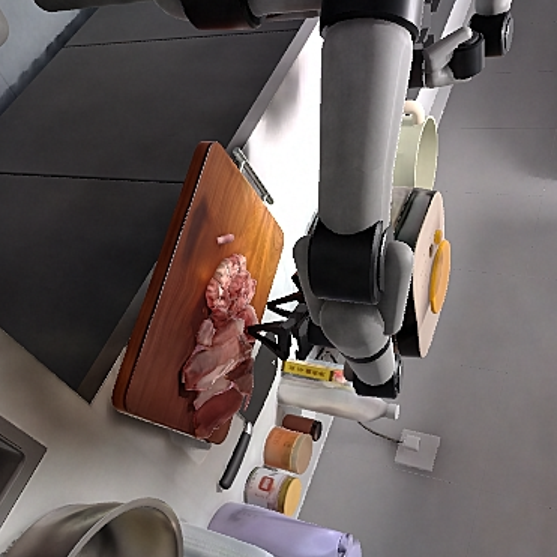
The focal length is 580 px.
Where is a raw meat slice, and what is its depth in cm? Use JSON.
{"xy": [228, 400], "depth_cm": 90.0}
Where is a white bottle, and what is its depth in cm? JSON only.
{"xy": [286, 394], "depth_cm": 119.8}
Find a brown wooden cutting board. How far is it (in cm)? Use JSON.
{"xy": [248, 218], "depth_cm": 93.5}
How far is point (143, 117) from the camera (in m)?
1.153
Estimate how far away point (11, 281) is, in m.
0.966
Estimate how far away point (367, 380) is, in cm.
74.4
